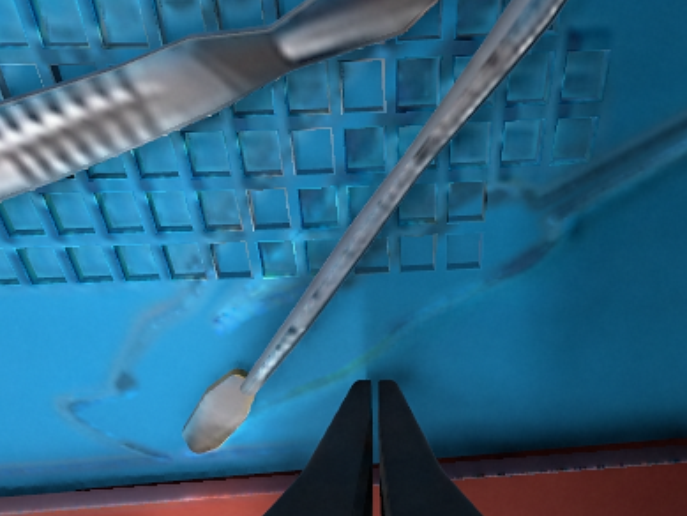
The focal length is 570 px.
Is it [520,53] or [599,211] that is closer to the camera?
[520,53]

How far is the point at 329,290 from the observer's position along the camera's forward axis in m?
0.094

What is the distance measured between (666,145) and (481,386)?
0.187ft

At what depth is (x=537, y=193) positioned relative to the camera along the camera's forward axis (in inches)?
3.60

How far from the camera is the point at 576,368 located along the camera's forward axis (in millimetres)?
111

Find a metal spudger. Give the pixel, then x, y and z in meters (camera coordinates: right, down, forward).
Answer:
(495, 53), at (0.020, -0.025, 0.072)

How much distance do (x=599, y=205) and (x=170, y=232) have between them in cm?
7.2

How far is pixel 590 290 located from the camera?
101mm

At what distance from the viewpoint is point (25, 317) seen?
4.24 inches

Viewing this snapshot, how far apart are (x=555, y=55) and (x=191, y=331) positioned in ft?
0.254

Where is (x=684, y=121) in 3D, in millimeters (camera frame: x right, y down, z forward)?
(53, -21, 84)

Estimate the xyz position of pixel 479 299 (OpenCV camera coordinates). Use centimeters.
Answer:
(2.6, 0.8, 10.3)

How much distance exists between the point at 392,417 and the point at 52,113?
66mm

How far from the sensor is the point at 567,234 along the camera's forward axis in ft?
0.313

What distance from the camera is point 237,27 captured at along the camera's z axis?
0.083m

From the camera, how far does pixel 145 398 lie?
0.118 meters
